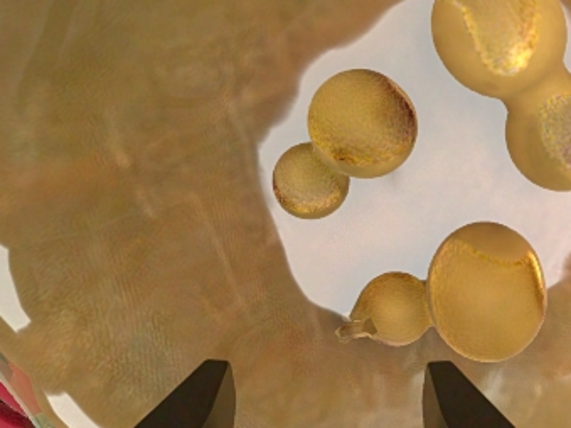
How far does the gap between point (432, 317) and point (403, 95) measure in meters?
0.055

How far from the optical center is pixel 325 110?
112 millimetres

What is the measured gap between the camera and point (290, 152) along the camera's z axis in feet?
0.416

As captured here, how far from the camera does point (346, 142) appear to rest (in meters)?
0.111

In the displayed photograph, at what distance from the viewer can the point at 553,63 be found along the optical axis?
9.8 cm

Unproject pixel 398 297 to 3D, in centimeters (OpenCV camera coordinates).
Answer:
(2.8, 2.2, 13.5)

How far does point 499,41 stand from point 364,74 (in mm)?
31

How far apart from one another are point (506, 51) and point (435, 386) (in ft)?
0.208

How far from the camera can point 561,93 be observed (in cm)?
10.3

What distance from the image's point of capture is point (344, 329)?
5.79 inches

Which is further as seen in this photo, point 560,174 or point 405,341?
point 405,341

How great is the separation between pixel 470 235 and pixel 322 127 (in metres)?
0.045

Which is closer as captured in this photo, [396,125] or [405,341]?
[396,125]

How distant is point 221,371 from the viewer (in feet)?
0.275

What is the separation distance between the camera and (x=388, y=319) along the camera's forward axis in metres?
0.135

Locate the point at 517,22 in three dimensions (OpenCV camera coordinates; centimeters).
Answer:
(4.4, -3.6, 9.2)

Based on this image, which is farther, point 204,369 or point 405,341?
point 405,341

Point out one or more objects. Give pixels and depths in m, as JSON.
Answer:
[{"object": "gourd", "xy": [465, 275], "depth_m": 0.118}]
